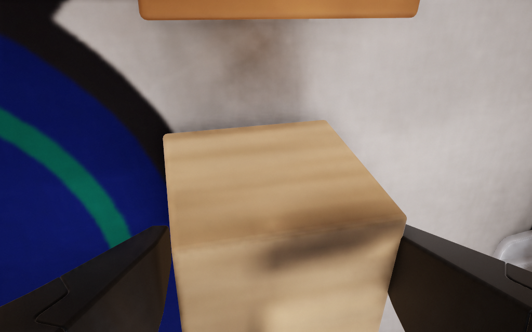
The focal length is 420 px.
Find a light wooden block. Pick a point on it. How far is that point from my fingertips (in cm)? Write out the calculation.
Where the fingertips would meet: pixel (266, 243), depth ~ 10.9 cm
Light wooden block: pixel (260, 188), depth ~ 9.7 cm
Ahead = object depth - fingertip depth = 9.7 - 10.9 = -1.2 cm
Right of the fingertips ~ -0.2 cm
Down from the fingertips ~ -1.5 cm
Distance = sqrt(ahead**2 + right**2 + down**2) = sqrt((-1.2)**2 + (-0.2)**2 + (-1.5)**2) = 1.9 cm
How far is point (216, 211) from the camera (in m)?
0.090
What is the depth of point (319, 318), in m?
0.100
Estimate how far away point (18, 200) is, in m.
0.133
